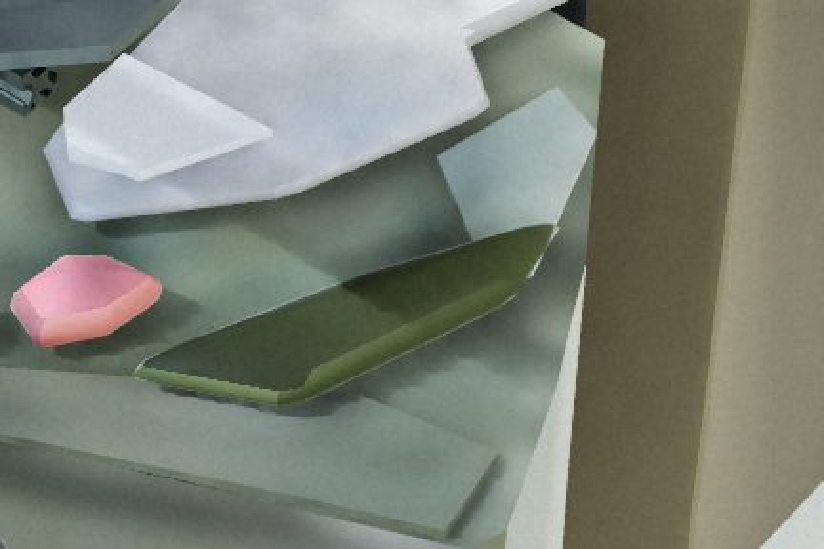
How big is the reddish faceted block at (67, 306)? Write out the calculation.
Actual span: about 4.8 cm
Opposite edges: (28, 333), (129, 266)
Apparent span = sqrt((129 - 28)^2 + (333 - 266)^2) = 121 px
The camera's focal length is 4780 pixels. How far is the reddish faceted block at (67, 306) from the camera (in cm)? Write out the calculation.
Depth = focal length * actual span / apparent span = 4780 * 4.8 / 121 = 189.6 cm
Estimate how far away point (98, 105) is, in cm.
192.5
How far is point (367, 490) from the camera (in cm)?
181.7
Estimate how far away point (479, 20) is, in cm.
196.7
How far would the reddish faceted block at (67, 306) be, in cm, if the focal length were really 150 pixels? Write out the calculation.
Depth = focal length * actual span / apparent span = 150 * 4.8 / 121 = 6.0 cm
